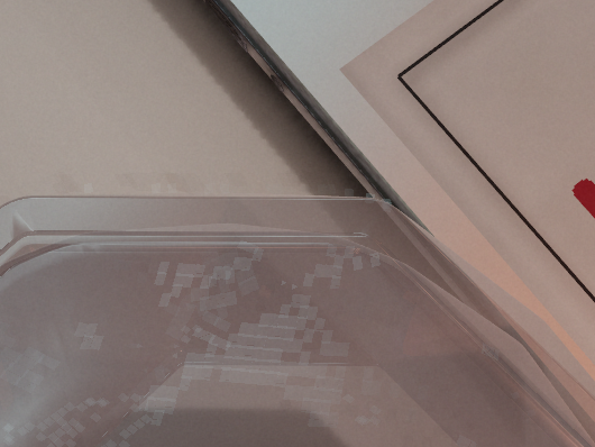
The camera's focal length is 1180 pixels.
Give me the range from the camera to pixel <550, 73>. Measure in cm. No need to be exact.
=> 20 cm.
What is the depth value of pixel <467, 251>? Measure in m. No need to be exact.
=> 0.20 m.
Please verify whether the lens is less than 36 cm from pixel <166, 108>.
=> Yes.
